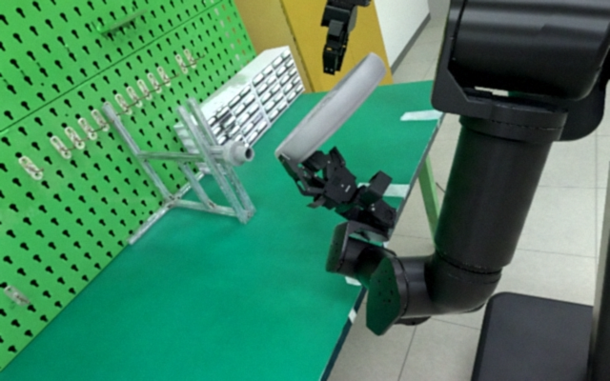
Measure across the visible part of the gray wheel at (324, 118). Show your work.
True size ≈ 25.2 cm
Edge pixels: (287, 156), (383, 61)
Apparent size = √((383 - 287)² + (156 - 61)²) = 135 px
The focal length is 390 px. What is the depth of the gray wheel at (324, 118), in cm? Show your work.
Distance = focal length × true size / apparent size = 390 × 25.2 / 135 = 72.8 cm
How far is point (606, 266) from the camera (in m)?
0.676
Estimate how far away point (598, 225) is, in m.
1.725
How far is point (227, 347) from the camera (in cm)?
86.6
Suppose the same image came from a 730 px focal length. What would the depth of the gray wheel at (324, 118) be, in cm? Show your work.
Distance = focal length × true size / apparent size = 730 × 25.2 / 135 = 136.3 cm
